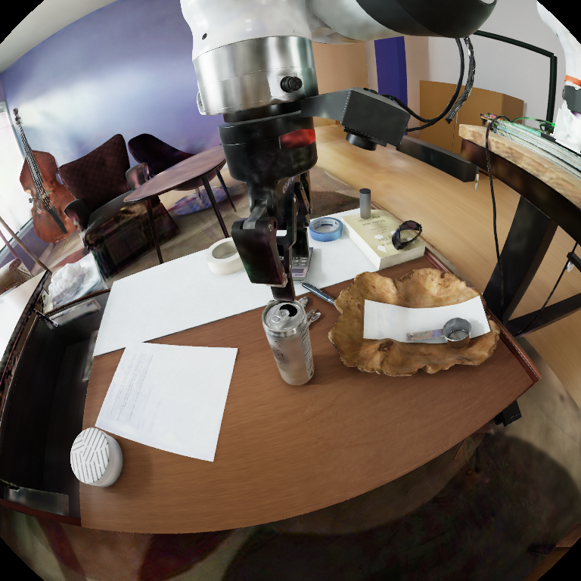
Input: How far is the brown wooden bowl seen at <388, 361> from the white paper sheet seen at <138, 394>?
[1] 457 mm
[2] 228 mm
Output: [1]
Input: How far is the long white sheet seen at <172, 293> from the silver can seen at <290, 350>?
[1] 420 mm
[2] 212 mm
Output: [1]
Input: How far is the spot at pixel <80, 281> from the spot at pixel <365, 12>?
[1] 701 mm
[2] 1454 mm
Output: [2]
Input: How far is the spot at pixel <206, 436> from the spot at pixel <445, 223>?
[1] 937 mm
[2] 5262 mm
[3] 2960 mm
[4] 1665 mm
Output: [4]
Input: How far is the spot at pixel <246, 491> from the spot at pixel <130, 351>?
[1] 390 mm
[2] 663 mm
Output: [1]
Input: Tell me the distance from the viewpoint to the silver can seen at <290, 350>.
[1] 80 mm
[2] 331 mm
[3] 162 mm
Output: [2]
